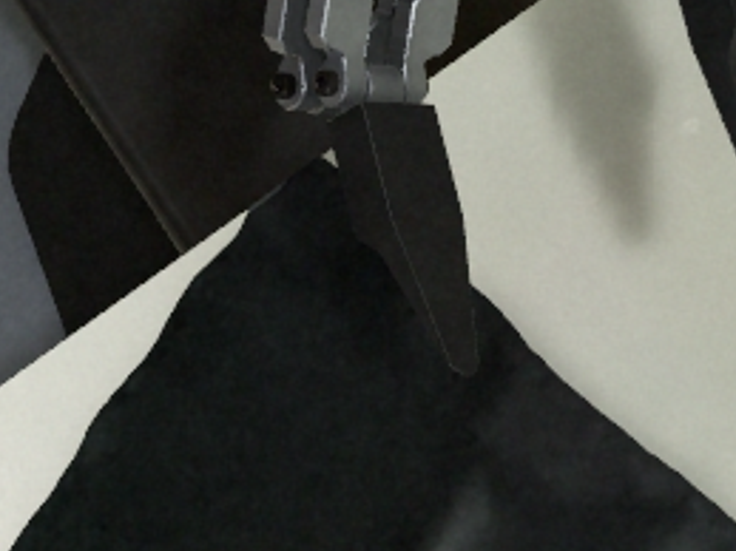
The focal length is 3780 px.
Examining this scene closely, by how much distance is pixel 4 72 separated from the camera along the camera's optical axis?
1.832 m

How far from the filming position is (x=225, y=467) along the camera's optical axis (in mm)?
950

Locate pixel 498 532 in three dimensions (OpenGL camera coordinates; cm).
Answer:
(3.1, -6.1, -89.4)

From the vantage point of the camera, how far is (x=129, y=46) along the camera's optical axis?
5.215ft

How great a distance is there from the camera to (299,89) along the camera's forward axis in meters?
0.789

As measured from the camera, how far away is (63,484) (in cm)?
98.0

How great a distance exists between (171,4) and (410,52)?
0.802 m

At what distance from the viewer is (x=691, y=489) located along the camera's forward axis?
0.872m

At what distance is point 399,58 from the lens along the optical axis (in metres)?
0.791

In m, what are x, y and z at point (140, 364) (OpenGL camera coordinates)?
(-0.059, -0.023, -0.986)

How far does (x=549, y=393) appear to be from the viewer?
0.907 meters

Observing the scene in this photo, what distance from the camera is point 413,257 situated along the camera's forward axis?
2.527ft

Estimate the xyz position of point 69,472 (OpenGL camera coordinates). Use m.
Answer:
(-0.077, -0.051, -0.981)
